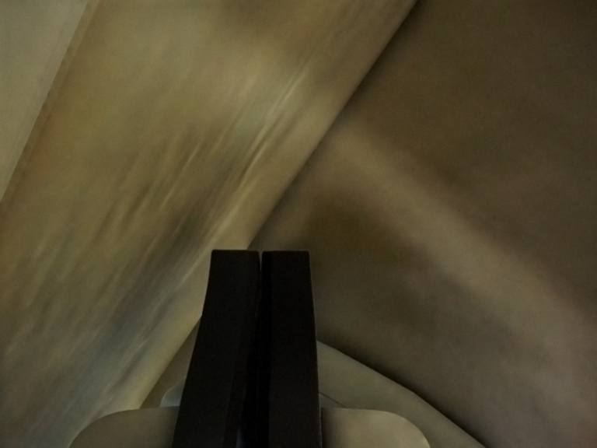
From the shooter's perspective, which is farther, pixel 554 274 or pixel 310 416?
pixel 554 274

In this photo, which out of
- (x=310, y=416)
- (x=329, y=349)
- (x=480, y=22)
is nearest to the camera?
(x=310, y=416)

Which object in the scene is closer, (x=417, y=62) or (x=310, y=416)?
(x=310, y=416)

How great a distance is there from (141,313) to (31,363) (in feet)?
0.083

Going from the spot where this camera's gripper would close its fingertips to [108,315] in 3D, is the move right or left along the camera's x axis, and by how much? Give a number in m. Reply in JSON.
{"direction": "left", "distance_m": 0.017}

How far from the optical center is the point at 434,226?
0.114 m

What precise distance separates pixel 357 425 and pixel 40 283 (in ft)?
0.125

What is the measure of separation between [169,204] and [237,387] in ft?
0.070

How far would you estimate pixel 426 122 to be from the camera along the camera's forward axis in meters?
0.110

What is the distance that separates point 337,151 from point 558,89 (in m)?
0.036

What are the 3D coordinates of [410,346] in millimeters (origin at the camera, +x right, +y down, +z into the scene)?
(20, 21, 122)

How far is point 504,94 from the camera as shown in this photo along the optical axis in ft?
0.342

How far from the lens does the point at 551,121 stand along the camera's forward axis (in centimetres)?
10.3

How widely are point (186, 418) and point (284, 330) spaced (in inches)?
0.67

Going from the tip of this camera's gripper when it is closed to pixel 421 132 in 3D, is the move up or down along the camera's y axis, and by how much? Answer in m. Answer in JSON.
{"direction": "up", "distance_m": 0.026}

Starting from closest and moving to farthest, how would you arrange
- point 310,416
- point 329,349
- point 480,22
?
point 310,416
point 480,22
point 329,349

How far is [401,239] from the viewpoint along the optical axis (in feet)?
0.384

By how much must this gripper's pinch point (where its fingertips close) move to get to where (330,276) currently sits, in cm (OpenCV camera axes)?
(1.1, -0.2, 2.0)

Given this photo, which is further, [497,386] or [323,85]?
[497,386]

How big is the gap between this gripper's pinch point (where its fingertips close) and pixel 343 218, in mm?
24

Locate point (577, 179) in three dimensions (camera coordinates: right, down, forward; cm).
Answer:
(4.1, -0.7, 10.3)

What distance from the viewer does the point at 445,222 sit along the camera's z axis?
0.113 meters

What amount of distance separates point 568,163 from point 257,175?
46mm

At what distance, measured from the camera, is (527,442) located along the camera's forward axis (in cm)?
11.8

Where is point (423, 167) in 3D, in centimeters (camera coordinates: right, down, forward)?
(2.0, -0.9, 11.2)

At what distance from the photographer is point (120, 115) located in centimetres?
4.9

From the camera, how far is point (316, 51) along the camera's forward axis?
7.9 cm
